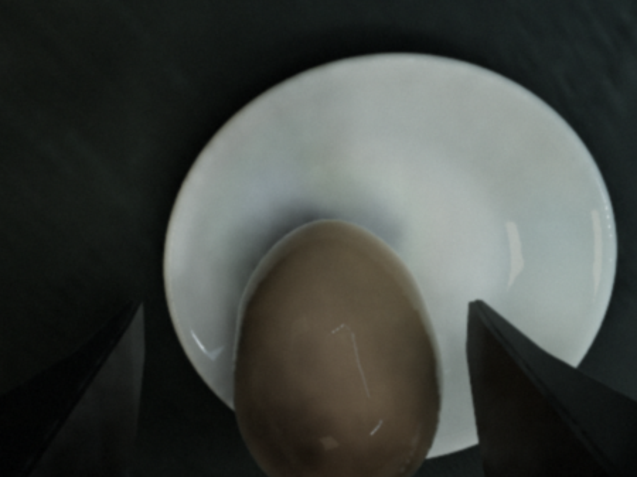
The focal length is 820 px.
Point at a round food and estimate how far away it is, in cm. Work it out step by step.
Pixel: (307, 411)
Edges: (233, 364), (442, 364)
Size in pixels = 442 - 233 = 209 px
Actual size ≈ 4.2 cm
Distance from the camera = focal length · actual size / size in pixels = 820 · 4.2 / 209 = 16.5 cm
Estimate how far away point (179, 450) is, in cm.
21.3
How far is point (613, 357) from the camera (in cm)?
20.3
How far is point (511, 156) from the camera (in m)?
0.177
